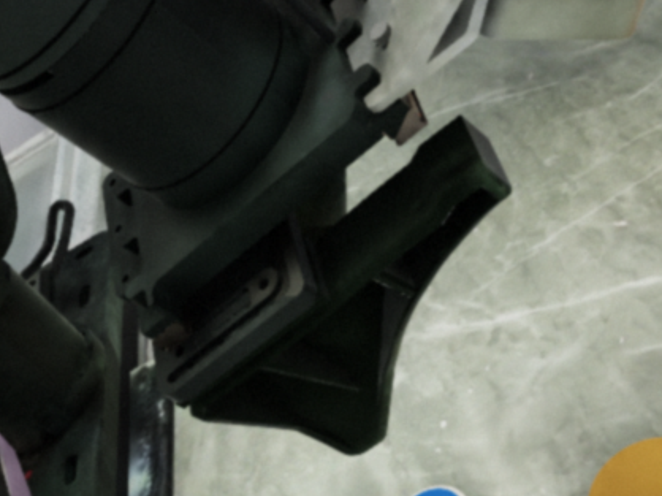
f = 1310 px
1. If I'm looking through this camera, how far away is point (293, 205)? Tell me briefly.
About 0.312 m from the camera.
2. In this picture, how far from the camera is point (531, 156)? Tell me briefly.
About 0.540 m from the camera.
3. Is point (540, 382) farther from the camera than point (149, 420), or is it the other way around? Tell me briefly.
Point (149, 420), I'd say.
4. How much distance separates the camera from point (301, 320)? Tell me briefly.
Somewhere near 0.316 m.
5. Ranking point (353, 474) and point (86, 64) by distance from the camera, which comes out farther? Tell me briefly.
Point (353, 474).
